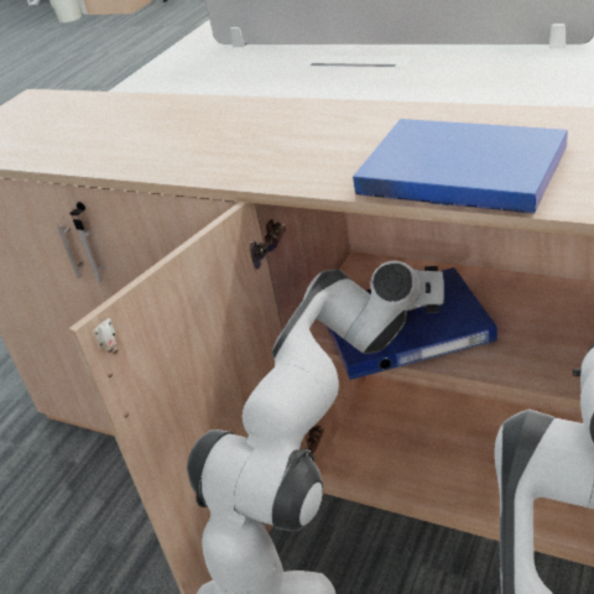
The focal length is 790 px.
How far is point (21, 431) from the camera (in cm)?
238.1
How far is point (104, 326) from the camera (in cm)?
128.4
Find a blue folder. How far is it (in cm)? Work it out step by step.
Location: (520, 161)
Edge pixels: (367, 159), (555, 171)
Size in pixels = √((555 − 367)² + (171 − 159)²) = 188 px
Real size ≈ 32.1 cm
Distance from the camera = focal length × real size / size in pixels = 790 × 32.1 / 188 = 134.9 cm
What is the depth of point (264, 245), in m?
1.561
